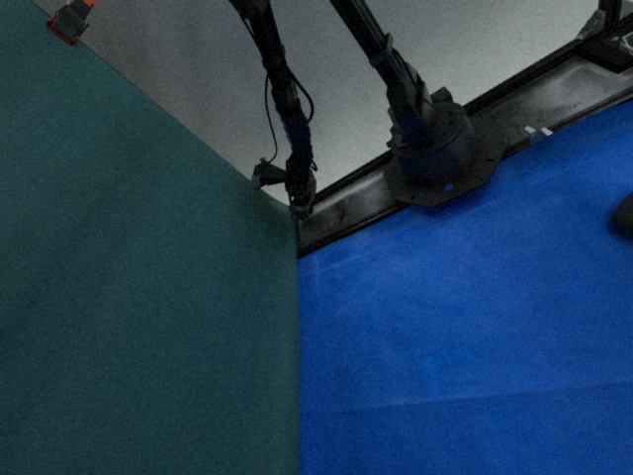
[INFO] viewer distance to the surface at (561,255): 328 mm
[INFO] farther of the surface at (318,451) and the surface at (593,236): The surface at (318,451)
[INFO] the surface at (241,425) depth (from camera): 375 mm
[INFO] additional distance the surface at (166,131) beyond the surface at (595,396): 238 mm
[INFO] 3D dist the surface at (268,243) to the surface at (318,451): 401 mm
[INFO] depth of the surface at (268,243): 601 mm
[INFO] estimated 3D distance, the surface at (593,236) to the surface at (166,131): 707 mm
